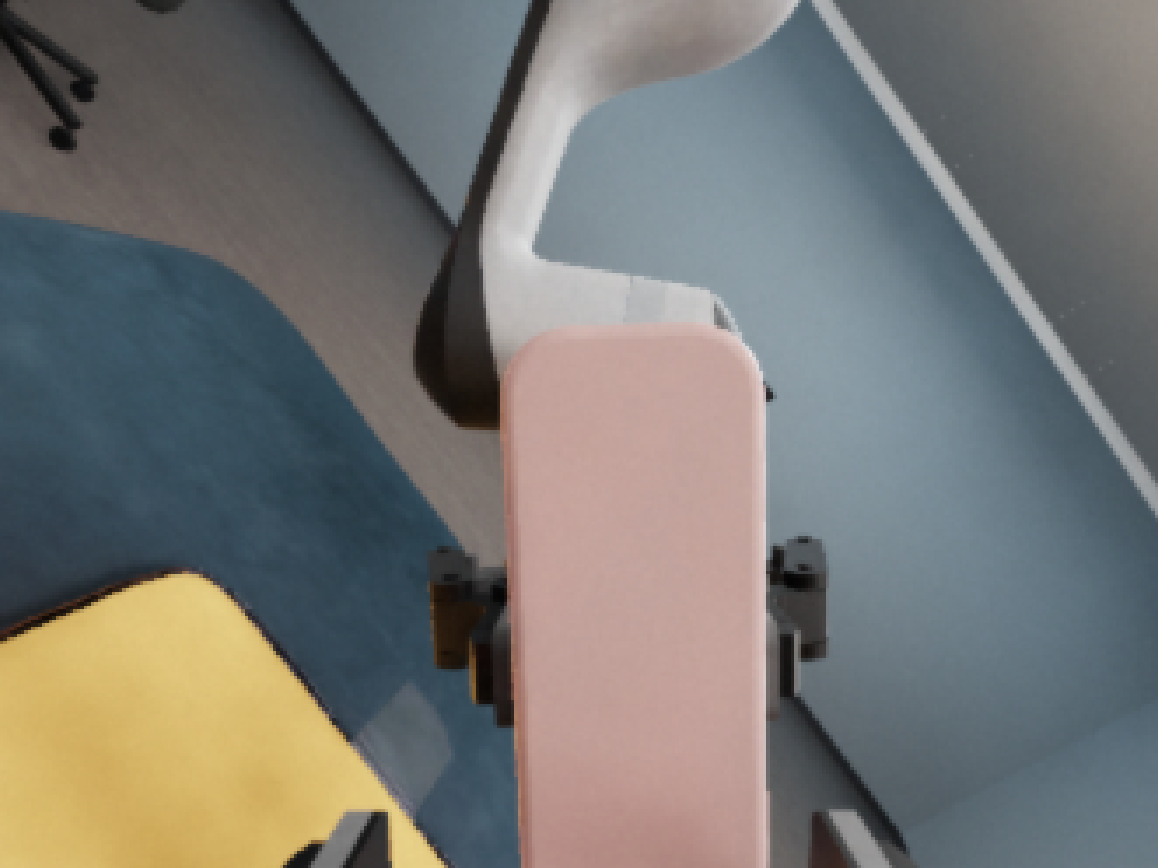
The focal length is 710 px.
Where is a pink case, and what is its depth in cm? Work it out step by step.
Position in the image: (610, 474)
Opposite edges: (514, 727), (765, 725)
Size in the image = √((765 − 514)² + (727 − 725)²) = 251 px
Real size ≈ 5.0 cm
Depth = focal length × real size ÷ size in the image = 710 × 5.0 ÷ 251 = 14.1 cm
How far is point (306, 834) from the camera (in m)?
0.310
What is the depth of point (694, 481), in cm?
13.6
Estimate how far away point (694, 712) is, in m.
0.140
